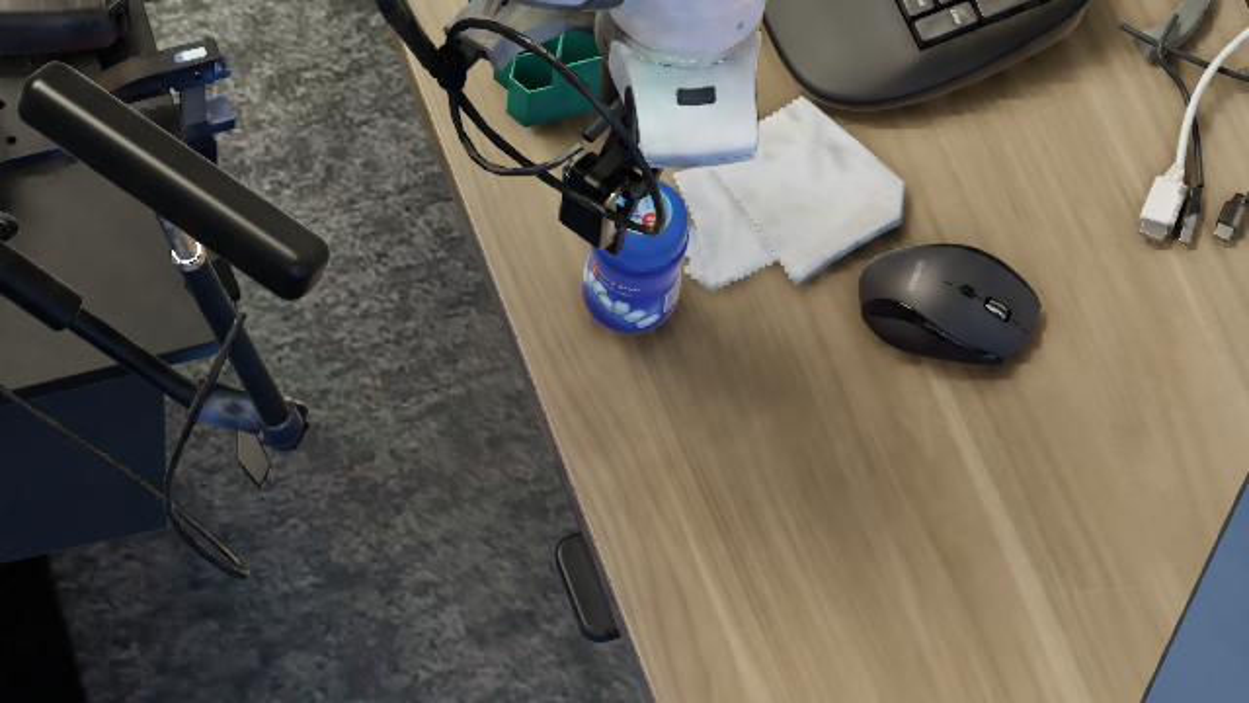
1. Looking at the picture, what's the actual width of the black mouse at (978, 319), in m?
0.07 m
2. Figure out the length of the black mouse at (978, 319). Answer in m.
0.11 m
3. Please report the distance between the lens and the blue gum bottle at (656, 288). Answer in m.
2.51 m
